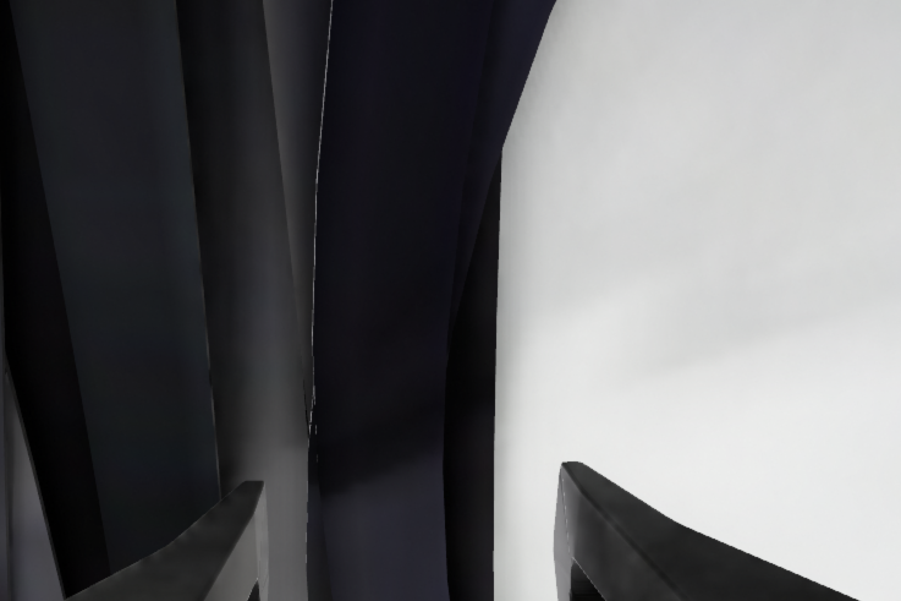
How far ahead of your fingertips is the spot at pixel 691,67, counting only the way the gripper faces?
16 mm.
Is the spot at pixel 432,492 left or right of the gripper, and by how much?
3 mm right.
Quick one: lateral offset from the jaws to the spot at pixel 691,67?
34 mm right.
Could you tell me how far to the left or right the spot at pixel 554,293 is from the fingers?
20 mm right.
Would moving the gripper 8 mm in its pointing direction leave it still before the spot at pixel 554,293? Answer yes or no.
Yes.
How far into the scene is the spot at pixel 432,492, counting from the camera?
189 mm.
